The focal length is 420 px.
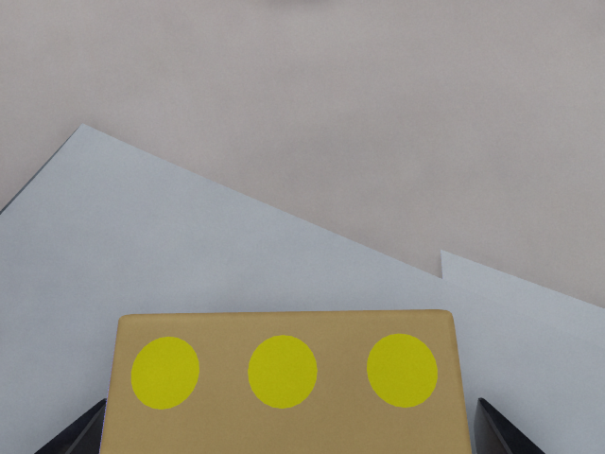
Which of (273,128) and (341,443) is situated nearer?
(341,443)

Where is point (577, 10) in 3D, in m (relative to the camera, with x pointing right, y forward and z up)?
(0.109, 0.168, 0.085)

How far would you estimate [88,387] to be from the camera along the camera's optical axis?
0.123 m

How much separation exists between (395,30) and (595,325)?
125mm

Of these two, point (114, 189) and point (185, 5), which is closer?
point (114, 189)

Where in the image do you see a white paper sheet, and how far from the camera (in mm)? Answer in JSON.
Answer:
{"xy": [584, 326], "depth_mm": 124}

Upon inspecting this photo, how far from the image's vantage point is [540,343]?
0.123 metres

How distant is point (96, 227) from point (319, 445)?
11.0cm

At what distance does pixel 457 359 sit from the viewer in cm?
6.8

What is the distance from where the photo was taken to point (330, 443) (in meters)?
0.064

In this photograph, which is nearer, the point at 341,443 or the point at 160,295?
the point at 341,443

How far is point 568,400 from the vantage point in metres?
0.117

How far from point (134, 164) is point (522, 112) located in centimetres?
13.9

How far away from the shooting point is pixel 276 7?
0.175 metres

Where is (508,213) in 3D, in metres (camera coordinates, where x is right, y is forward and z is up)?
(0.067, 0.139, 0.004)

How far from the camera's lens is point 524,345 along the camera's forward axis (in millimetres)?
123

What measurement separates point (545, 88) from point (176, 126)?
136mm

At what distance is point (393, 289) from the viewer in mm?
130
